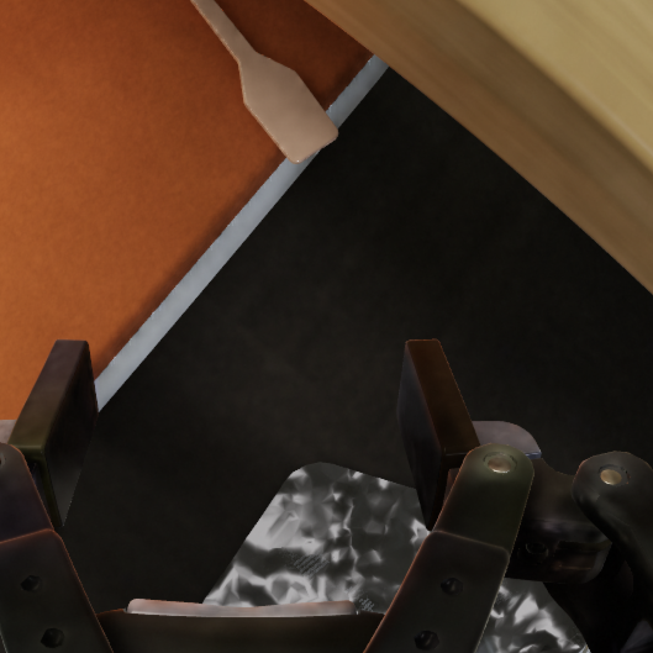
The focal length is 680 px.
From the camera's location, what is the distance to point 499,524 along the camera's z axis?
9.7 centimetres

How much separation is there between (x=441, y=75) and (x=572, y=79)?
24 millimetres

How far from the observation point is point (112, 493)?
2.411 ft

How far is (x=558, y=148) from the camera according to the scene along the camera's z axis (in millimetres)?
104

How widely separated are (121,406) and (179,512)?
0.457 ft

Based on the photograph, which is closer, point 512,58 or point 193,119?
point 512,58

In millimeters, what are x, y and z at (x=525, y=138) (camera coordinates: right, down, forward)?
(34, -30, 107)

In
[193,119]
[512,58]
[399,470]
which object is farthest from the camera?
[399,470]

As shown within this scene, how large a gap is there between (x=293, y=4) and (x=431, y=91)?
0.524 feet

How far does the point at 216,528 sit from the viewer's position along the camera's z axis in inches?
30.02

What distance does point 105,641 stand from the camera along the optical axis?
73mm

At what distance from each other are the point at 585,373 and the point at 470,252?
0.243m

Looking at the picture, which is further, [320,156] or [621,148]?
[320,156]

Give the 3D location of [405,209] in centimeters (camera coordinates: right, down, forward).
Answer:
(10.2, -14.8, 85.8)

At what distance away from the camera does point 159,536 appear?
0.745m

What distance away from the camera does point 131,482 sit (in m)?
0.741

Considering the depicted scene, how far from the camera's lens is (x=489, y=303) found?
0.877 meters
